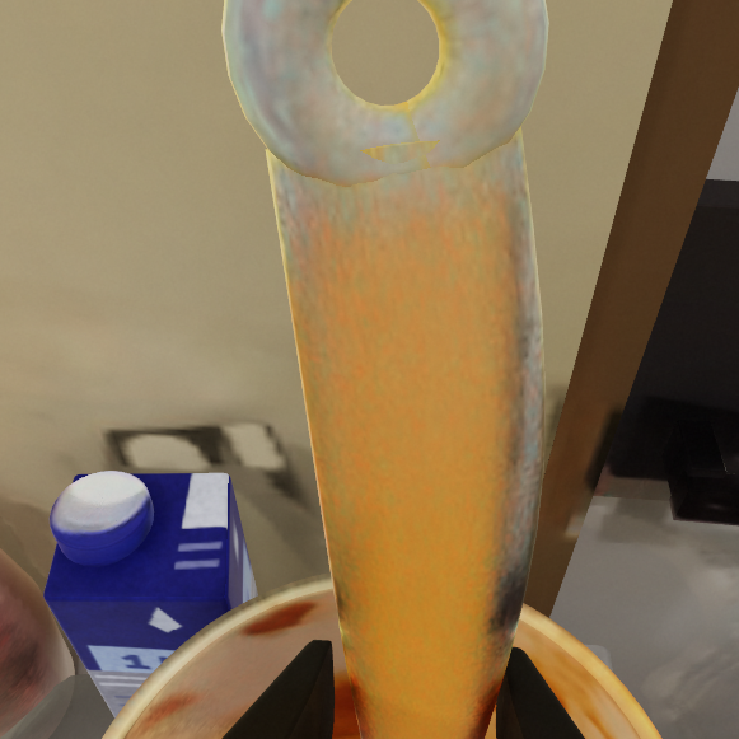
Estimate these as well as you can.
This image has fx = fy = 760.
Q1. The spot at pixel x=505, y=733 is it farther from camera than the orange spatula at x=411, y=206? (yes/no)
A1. Yes.

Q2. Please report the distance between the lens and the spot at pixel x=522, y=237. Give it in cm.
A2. Approx. 5.8 centimetres.

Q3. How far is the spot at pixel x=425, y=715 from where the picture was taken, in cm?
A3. Approx. 9.5 centimetres.

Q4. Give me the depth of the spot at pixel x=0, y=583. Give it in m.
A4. Approx. 0.335 metres.

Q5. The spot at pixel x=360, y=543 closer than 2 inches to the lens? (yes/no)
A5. No.

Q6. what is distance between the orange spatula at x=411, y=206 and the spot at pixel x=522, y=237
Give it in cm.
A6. Approx. 0.9 centimetres.

